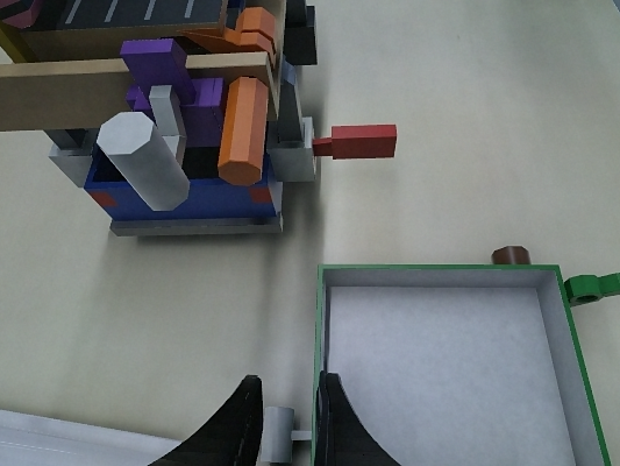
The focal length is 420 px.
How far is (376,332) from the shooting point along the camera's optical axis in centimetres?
23.6

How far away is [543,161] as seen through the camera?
288mm

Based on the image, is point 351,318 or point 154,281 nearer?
point 351,318

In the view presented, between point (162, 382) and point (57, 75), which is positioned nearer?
point (57, 75)

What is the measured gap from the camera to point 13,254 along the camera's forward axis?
28.8cm

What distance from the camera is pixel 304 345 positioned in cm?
24.1

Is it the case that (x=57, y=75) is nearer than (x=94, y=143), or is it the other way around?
(x=57, y=75)

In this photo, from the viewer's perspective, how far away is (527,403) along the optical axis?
21.2cm

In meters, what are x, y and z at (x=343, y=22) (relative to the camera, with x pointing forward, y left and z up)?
(0.378, -0.031, 0.188)

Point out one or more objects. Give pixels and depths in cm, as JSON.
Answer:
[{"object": "red block", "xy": [339, 146], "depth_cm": 23.1}]

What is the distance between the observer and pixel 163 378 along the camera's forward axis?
0.785ft

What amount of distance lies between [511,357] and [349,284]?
0.314ft

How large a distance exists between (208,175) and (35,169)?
6.50 inches

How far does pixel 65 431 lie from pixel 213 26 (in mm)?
206

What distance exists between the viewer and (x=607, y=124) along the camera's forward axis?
0.980ft

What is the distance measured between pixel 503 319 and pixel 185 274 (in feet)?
0.629

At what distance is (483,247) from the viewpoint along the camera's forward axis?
260 millimetres

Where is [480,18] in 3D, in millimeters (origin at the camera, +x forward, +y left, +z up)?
(366, -151, 189)
